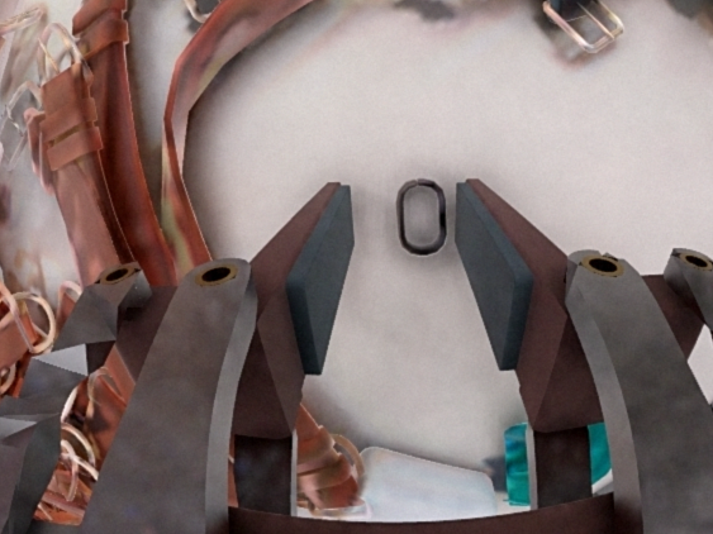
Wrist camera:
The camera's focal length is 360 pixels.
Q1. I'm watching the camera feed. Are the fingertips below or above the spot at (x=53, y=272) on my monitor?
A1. above

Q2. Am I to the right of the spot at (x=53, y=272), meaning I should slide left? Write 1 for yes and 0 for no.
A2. 1

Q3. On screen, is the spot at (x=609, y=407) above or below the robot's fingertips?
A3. below

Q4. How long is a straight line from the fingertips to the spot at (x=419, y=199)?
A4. about 1.5 centimetres

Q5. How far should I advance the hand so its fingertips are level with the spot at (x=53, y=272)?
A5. about 1.2 centimetres

